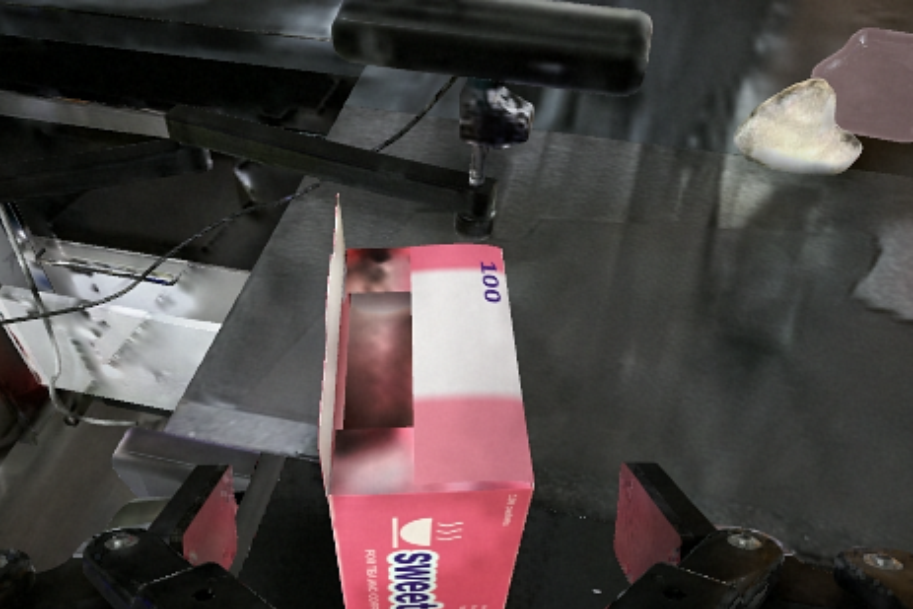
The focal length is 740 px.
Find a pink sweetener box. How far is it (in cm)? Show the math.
Location: (442, 505)
Endpoints: (319, 406), (522, 406)
Apparent span = 522 − 319 = 203 px
Actual span ≈ 7.2 cm
Depth = focal length × actual span ÷ apparent span = 740 × 7.2 ÷ 203 = 26.2 cm
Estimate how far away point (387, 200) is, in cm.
59.2
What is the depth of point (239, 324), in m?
0.503
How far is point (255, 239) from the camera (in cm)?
114.2
